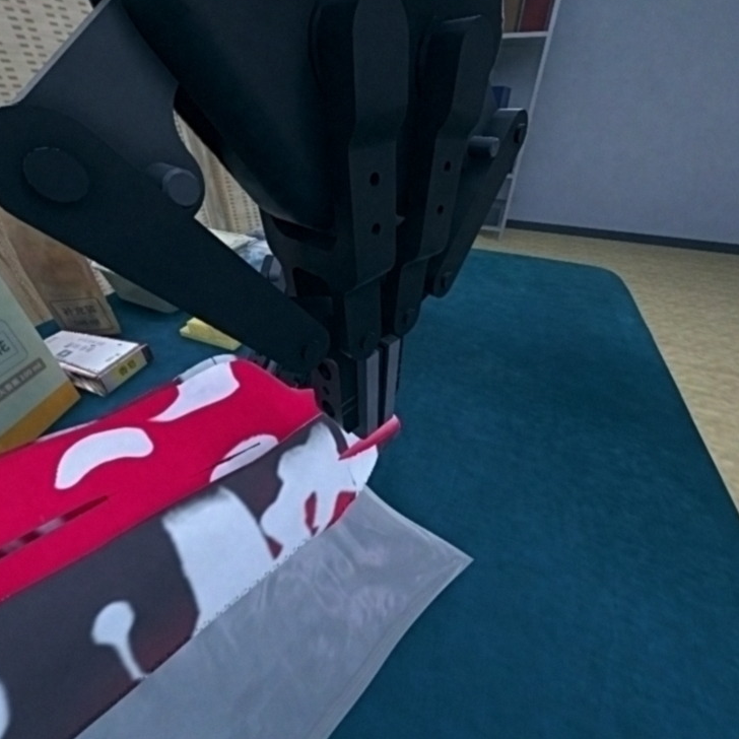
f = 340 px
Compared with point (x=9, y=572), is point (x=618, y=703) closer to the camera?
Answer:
no
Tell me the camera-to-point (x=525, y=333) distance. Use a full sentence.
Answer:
Seen from the camera, point (x=525, y=333) lies at a depth of 0.42 metres.
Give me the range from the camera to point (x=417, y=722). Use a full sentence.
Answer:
Seen from the camera, point (x=417, y=722) lies at a depth of 0.17 metres.
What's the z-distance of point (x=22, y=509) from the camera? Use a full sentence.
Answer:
The camera is separated from point (x=22, y=509) by 0.12 metres.
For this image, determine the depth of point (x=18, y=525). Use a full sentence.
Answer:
Measured from the camera, point (x=18, y=525) is 0.11 metres away.
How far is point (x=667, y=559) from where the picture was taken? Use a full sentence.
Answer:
In this image, the depth of point (x=667, y=559) is roughly 0.22 metres.
